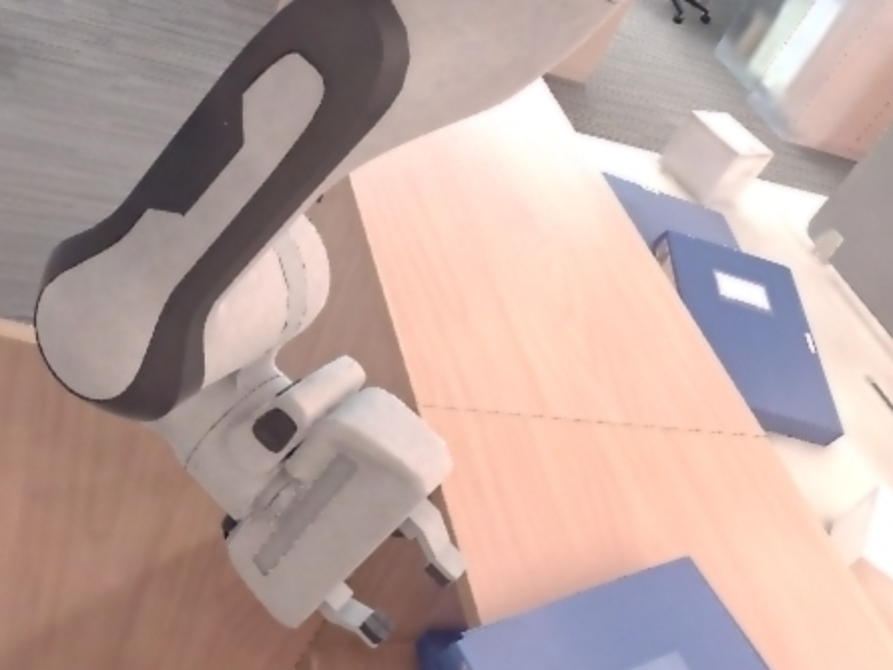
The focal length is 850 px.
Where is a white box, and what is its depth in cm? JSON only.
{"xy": [713, 151], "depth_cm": 161.2}
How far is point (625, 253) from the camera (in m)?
1.07
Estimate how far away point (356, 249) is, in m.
0.93
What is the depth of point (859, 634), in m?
0.74
